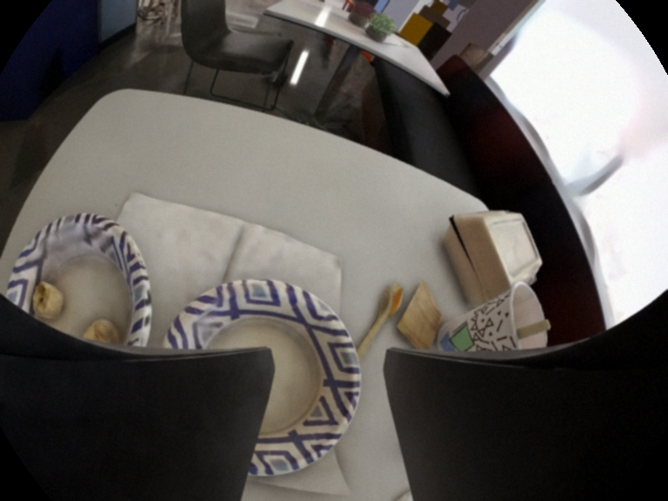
Q1. Roughly how far is the takeout container at x=488, y=273 from the spot at x=284, y=453 in the actual scene?
1) 0.30 m
2) 0.15 m
A1. 1) 0.30 m

Q2. What's the distance between the wooden spoon at x=395, y=297 and the spot at x=484, y=192?
1) 0.63 m
2) 1.91 m
3) 1.10 m
4) 3.32 m
A2. 3) 1.10 m

Q3. how far away is the spot at x=542, y=238 from the spot at x=424, y=75
1) 0.36 m
2) 0.53 m
3) 0.78 m
4) 0.25 m
A3. 3) 0.78 m

Q4. Need the camera-distance difference: the spot at x=424, y=75 minus the wooden spoon at x=395, y=297.
1) 0.53 m
2) 0.33 m
3) 0.21 m
4) 0.13 m
A4. 1) 0.53 m

Q5. the camera and the takeout container at x=488, y=273 less than 0.5 m apart?
1) Yes
2) No
A5. 1) Yes

Q6. Report the depth value at the spot at x=226, y=63.
1) 0.82 m
2) 0.41 m
3) 0.21 m
A6. 1) 0.82 m

